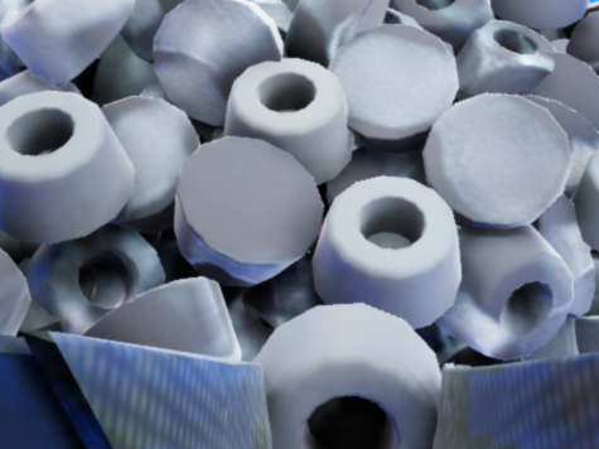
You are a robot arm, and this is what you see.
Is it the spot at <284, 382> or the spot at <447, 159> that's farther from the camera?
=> spot at <447, 159>
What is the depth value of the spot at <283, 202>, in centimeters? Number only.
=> 12.1
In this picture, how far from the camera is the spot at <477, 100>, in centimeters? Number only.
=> 12.7
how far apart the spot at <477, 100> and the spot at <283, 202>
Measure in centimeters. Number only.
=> 3.5
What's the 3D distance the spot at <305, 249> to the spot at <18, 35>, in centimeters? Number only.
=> 6.0
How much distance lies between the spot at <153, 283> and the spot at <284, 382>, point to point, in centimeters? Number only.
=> 5.7
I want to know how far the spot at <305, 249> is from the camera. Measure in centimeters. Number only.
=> 11.8
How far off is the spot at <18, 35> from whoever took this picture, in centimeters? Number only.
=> 13.3
